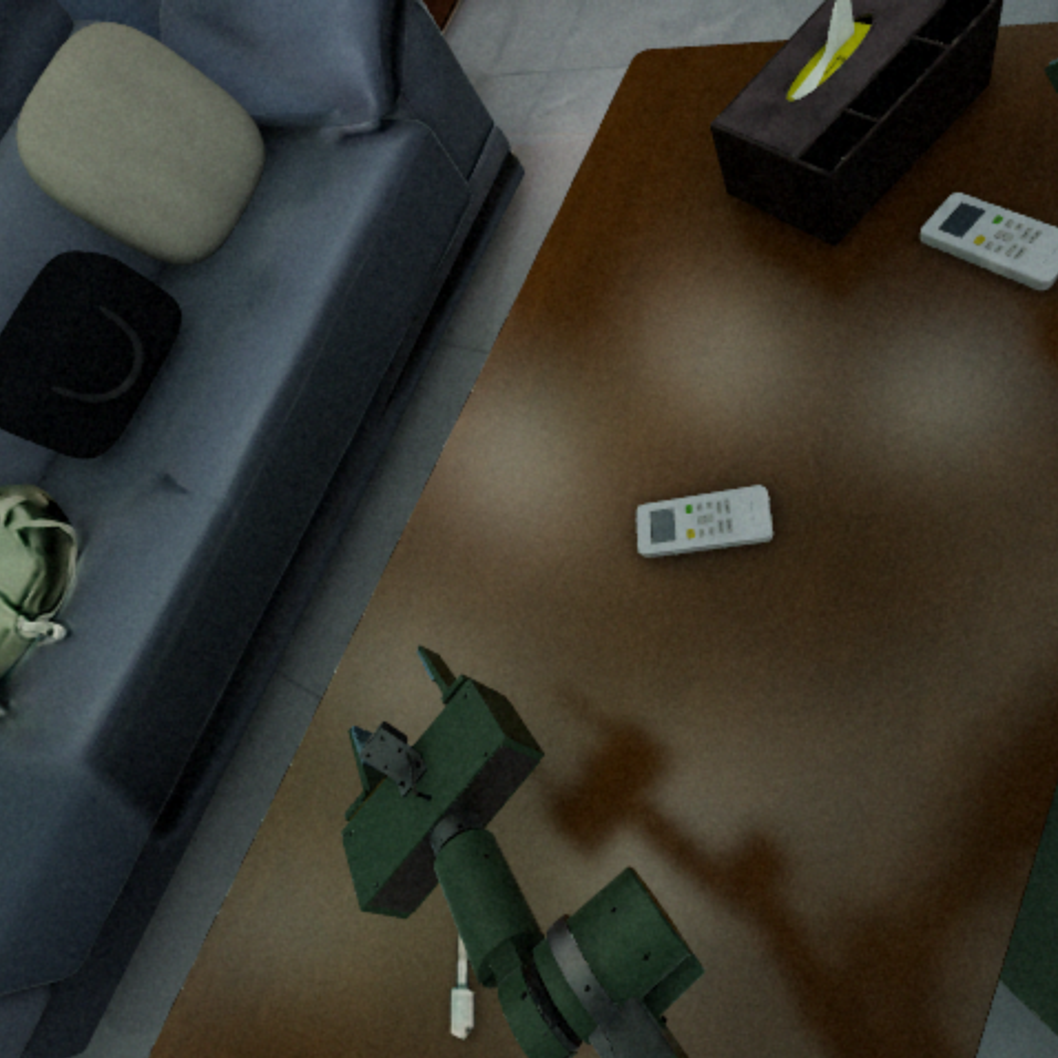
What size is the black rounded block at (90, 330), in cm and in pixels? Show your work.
True size ≈ 34.7 cm
Opposite edges: (28, 440), (128, 266)
Size in pixels = sqrt((128 - 28)^2 + (440 - 266)^2) = 201 px
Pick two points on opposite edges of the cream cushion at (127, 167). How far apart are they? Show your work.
True size ≈ 35.5 cm
Opposite edges: (91, 225), (192, 65)
Size in pixels = sqrt((192 - 91)^2 + (225 - 65)^2) = 189 px
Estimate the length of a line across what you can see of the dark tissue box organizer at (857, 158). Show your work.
True size ≈ 18.8 cm
Opposite edges: (794, 31), (924, 152)
Size in pixels = sqrt((924 - 794)^2 + (152 - 31)^2) = 178 px
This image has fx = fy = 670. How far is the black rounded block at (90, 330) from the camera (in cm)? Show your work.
Distance = focal length * true size / size in pixels = 670 * 34.7 / 201 = 115.7 cm
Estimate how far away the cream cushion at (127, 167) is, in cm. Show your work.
Distance = focal length * true size / size in pixels = 670 * 35.5 / 189 = 125.8 cm
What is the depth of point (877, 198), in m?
0.71
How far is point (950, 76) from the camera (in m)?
0.65
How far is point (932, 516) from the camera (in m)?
0.59
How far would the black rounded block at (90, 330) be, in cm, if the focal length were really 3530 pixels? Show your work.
Distance = focal length * true size / size in pixels = 3530 * 34.7 / 201 = 609.4 cm
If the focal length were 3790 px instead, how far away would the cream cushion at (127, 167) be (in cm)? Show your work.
Distance = focal length * true size / size in pixels = 3790 * 35.5 / 189 = 711.9 cm
